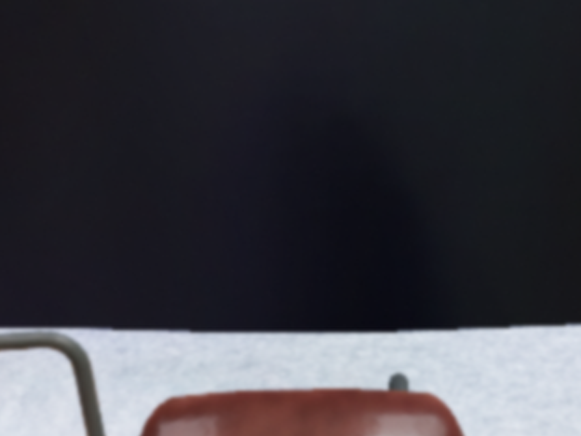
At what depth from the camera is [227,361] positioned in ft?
4.984

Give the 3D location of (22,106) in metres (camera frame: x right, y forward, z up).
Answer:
(-0.243, 1.193, 0.101)

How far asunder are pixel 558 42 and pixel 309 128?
0.229 m

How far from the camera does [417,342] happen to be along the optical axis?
1522 millimetres

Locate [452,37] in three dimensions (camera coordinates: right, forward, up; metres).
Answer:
(0.137, 1.105, 0.153)

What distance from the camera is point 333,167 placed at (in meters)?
1.180

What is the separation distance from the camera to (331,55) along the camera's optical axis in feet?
3.694

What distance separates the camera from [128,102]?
117.7 centimetres

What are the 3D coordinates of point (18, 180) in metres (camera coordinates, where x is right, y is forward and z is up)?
(-0.255, 1.233, 0.035)

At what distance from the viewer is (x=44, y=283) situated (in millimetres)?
1292

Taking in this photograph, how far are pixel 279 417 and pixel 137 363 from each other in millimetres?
1491

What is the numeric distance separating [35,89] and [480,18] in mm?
402

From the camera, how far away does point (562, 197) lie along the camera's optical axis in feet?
3.854

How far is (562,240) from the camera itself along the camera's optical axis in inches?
47.10

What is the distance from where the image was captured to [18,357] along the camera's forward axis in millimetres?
1564
